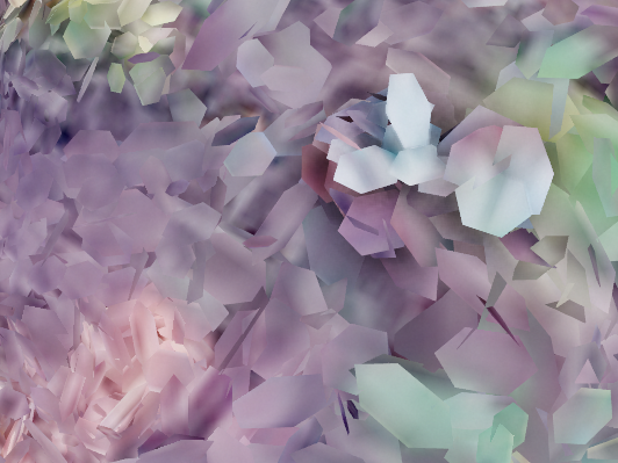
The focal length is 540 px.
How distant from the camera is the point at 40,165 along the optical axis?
0.489ft

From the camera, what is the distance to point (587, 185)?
0.103m

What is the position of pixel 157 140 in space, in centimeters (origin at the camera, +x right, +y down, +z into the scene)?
(-4.0, -2.4, 13.7)

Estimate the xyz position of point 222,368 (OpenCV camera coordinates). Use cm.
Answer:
(-2.0, 3.2, 12.1)

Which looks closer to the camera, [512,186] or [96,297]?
[512,186]

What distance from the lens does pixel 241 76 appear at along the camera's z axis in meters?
0.136

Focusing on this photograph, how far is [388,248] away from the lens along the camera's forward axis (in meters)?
0.105

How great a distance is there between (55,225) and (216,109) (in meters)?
0.061

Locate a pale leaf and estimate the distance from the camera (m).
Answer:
(495, 196), 0.092 m

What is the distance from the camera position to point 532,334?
9.5cm

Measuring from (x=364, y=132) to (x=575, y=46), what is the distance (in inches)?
2.16

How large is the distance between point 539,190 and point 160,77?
9.6 centimetres

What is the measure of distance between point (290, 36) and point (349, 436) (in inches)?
3.85

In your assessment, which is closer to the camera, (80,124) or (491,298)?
(491,298)

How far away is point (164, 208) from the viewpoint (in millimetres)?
134

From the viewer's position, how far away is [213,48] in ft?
0.425

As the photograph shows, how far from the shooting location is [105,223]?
0.453ft

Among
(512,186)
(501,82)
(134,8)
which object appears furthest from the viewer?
(134,8)
